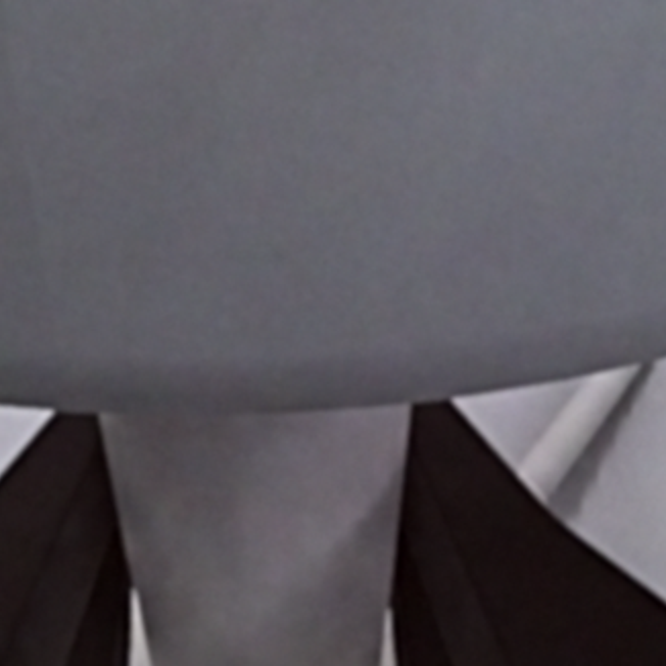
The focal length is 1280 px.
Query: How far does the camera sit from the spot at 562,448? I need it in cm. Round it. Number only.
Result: 21
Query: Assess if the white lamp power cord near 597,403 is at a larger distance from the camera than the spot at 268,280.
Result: yes
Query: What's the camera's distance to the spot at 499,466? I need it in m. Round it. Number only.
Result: 0.09
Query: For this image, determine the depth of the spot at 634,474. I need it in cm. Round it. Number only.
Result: 23
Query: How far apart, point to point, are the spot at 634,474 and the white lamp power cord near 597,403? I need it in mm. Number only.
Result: 18
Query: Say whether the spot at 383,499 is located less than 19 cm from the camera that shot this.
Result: yes
